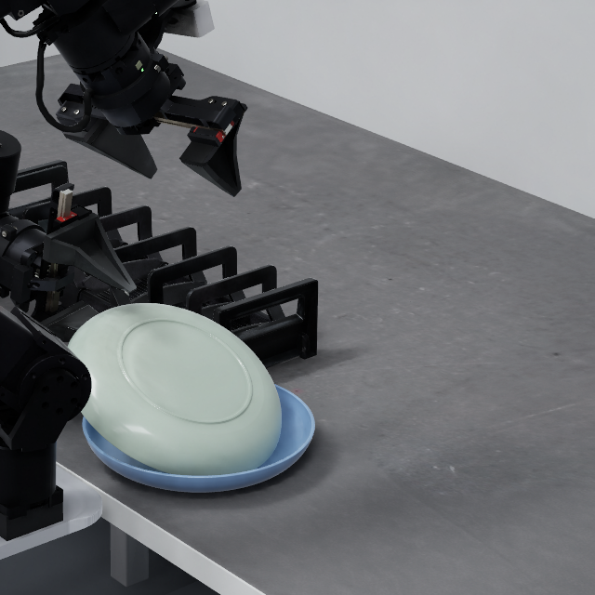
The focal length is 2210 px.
lens-to-surface at column 2, row 288 distance (metres): 1.91
the surface at column 252, row 283 depth (from camera) (metres): 2.05
distance the surface at column 363, row 405 to the surface at column 123, row 572 (metres): 1.20
depth at the surface at column 229, row 180 (metres): 1.71
depth to the surface at column 363, row 405 (metres): 1.97
farther from lens, the surface at column 123, row 572 or the surface at column 453, row 214: surface at column 123, row 572
